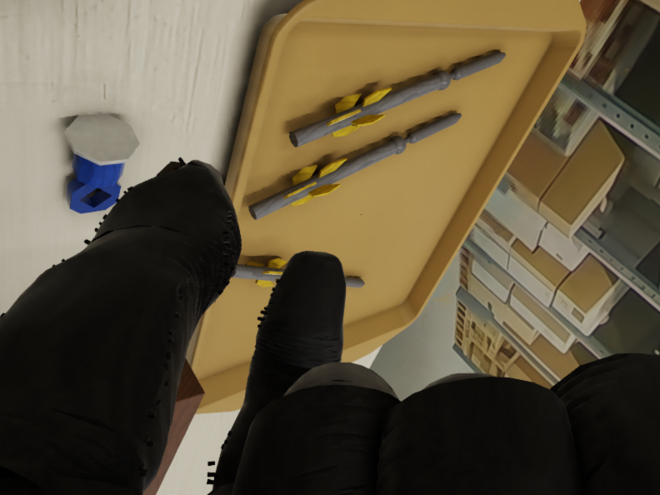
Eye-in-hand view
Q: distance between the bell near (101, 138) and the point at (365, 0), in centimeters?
15.0 cm
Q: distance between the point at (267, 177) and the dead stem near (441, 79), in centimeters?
13.9 cm
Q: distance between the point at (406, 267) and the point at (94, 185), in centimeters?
37.9 cm
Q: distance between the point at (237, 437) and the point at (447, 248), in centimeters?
51.1 cm
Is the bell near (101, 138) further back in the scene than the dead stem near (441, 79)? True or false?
false
